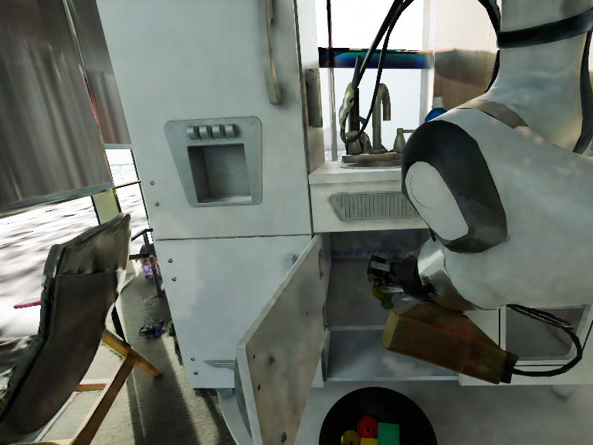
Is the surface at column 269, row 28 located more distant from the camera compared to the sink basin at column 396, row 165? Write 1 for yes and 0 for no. 0
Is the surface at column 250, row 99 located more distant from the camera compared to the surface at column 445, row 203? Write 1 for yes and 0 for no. 1
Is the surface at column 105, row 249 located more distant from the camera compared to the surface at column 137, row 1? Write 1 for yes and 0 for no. 1
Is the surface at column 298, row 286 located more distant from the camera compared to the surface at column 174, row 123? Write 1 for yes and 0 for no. 0
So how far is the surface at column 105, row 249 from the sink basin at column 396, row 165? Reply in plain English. That's roughly 117.0 cm.
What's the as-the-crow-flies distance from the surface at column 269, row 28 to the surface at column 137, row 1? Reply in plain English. I'd say 17.5 cm.
